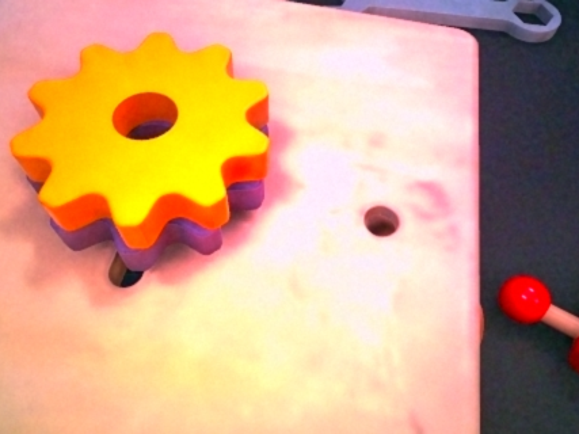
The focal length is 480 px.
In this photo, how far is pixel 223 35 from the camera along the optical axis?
144 millimetres

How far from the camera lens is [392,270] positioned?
0.344 feet

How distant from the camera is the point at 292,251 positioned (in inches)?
4.20

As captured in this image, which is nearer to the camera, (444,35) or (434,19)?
(444,35)

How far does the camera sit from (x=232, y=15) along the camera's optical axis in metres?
0.149

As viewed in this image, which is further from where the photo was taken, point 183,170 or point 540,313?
point 540,313

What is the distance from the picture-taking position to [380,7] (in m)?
0.316

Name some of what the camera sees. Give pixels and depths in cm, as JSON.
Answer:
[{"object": "purple gear wheel", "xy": [90, 235], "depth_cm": 10.3}, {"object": "yellow gear", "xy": [224, 151], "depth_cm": 9.7}]

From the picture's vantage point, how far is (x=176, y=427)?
0.287 ft

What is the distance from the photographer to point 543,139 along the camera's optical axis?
0.894 feet

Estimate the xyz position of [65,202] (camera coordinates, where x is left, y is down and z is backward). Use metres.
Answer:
(0.042, -0.003, -0.090)

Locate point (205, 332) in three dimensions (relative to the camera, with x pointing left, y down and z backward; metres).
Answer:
(0.017, 0.023, -0.097)

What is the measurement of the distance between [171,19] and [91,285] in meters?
0.088

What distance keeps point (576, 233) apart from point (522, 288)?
64 millimetres

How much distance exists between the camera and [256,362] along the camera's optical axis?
0.308 feet

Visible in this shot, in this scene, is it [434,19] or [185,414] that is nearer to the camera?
[185,414]

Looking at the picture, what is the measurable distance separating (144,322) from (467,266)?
0.070 metres
